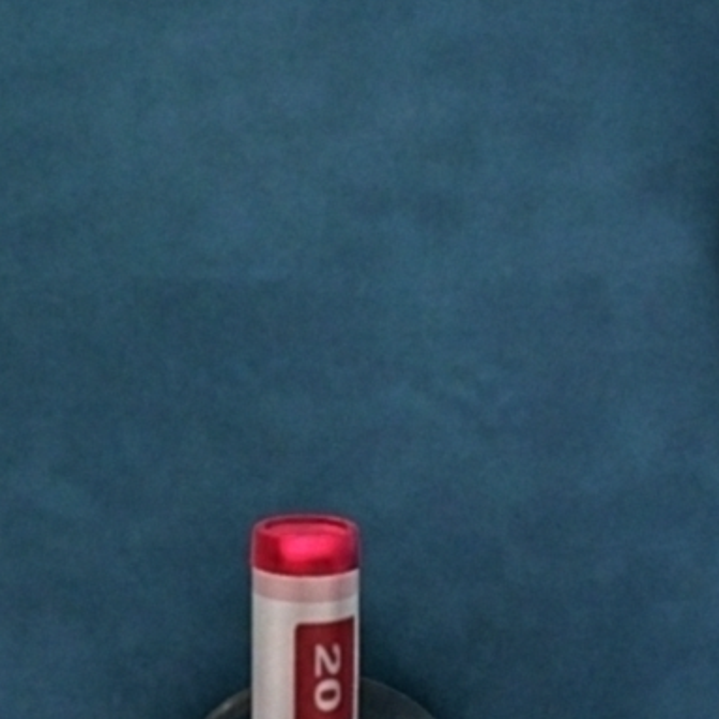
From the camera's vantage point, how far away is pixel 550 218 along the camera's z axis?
0.255m

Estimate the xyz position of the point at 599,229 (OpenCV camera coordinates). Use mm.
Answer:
(43, -23, 256)

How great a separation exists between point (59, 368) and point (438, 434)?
72 millimetres

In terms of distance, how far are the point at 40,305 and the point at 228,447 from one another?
0.044 meters

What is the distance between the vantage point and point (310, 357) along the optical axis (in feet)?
0.837

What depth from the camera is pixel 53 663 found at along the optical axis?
0.259 m

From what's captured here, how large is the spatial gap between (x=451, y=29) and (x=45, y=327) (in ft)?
0.296

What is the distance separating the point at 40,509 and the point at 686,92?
0.140m

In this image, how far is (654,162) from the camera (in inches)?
10.05

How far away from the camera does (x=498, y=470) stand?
26.1 cm

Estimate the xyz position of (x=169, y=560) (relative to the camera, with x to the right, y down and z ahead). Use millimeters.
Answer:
(-36, 38, 258)

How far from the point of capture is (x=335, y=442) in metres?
0.258

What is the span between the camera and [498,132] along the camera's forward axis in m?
0.252

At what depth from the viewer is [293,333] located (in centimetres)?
25.4

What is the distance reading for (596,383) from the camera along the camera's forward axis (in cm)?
26.0

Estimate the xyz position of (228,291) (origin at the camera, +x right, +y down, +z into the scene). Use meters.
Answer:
(-0.024, -0.012, 0.253)
